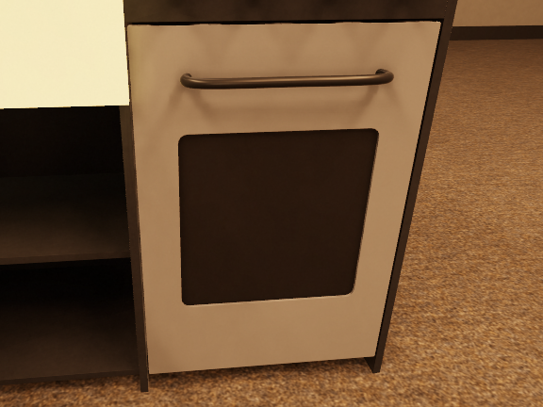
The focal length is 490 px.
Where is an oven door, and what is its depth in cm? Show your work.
Location: (281, 204)
Edges: (137, 199), (406, 195)
Apparent size = √((406 − 137)² + (199 − 195)²) = 269 px
Real size ≈ 29.0 cm
Depth = focal length × real size / apparent size = 490 × 29.0 / 269 = 52.8 cm
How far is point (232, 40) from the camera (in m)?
0.44
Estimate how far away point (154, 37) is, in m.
0.43
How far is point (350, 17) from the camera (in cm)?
44.2
